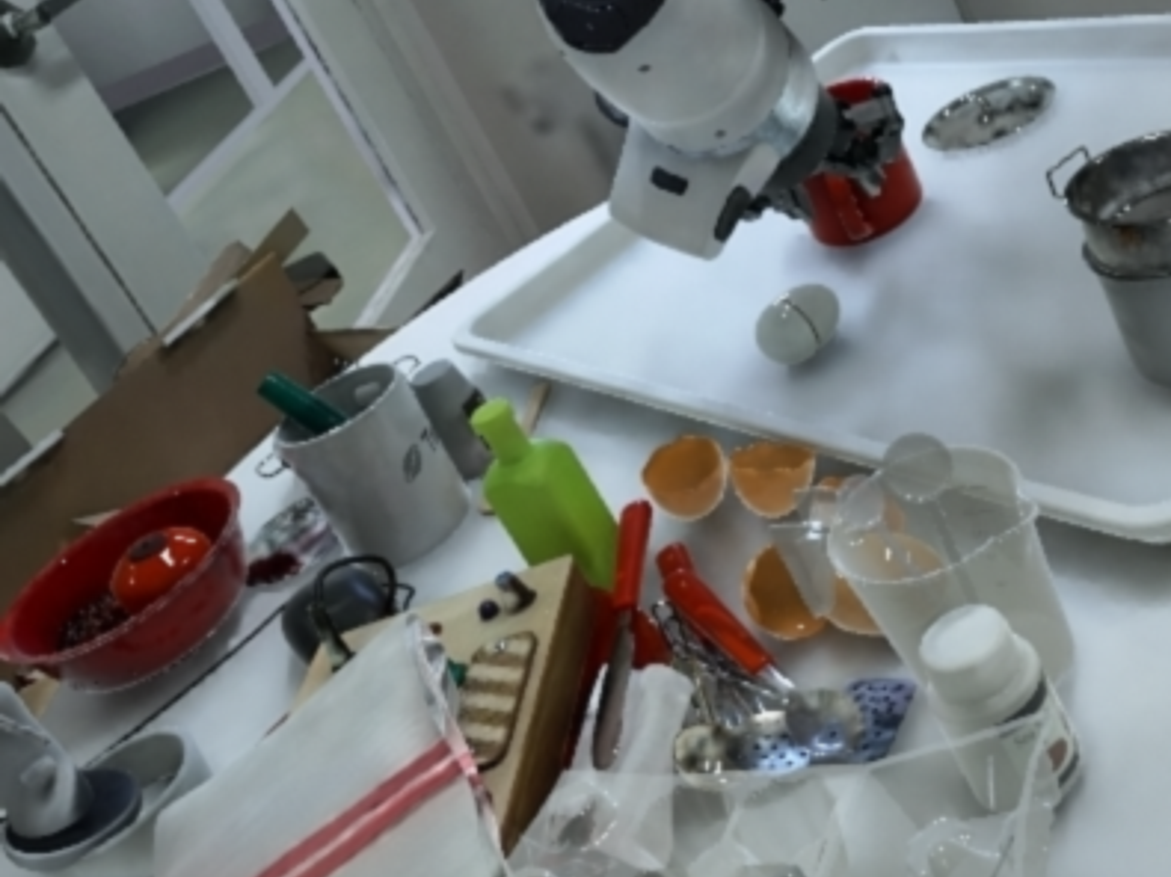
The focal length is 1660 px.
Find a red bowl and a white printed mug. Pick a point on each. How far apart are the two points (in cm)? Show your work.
Red bowl: pixel (220, 499), depth ~ 106.5 cm
White printed mug: pixel (369, 508), depth ~ 96.9 cm
Gap in the image plane ~ 11.8 cm
Depth gap = 106.5 - 96.9 = 9.6 cm
Distance = sqrt(gap in the image plane**2 + depth gap**2) = sqrt(11.8**2 + 9.6**2) = 15.2 cm
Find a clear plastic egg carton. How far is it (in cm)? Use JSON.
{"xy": [760, 848], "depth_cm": 63.3}
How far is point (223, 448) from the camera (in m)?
1.588
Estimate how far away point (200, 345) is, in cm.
157.1
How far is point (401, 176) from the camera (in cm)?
278.4
